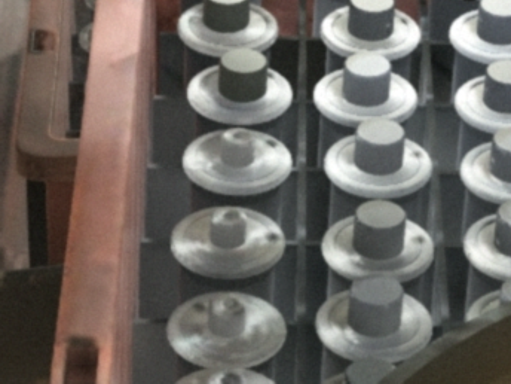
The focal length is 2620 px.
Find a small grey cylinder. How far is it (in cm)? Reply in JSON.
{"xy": [251, 70], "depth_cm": 81.3}
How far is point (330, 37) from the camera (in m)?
0.856
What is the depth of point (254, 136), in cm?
79.1
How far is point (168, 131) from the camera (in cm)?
85.3
